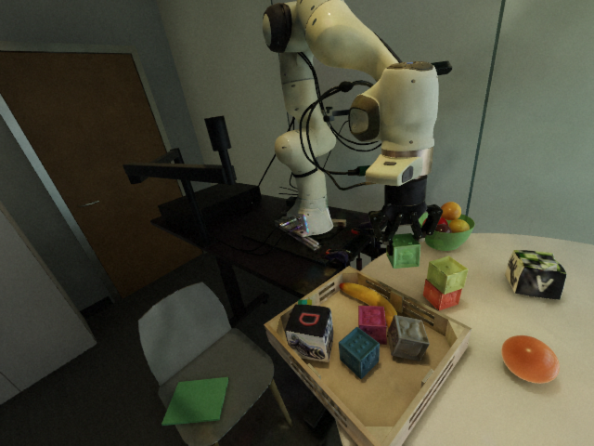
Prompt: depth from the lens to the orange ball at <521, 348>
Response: Seen from the camera, the orange ball at <521, 348> lies at a depth of 410 millimetres.

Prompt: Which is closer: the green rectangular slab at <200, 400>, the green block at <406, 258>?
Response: Checking the green rectangular slab at <200, 400> against the green block at <406, 258>, the one with less depth is the green block.

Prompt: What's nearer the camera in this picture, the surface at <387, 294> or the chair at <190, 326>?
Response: In the comparison between the surface at <387, 294> and the chair at <190, 326>, the closer to the camera is the surface at <387, 294>.

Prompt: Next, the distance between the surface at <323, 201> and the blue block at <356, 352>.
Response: The distance of the surface at <323, 201> from the blue block at <356, 352> is about 581 millimetres.

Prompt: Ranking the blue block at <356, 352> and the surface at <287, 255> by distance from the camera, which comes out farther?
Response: Checking the blue block at <356, 352> against the surface at <287, 255>, the farther from the camera turns out to be the surface at <287, 255>.

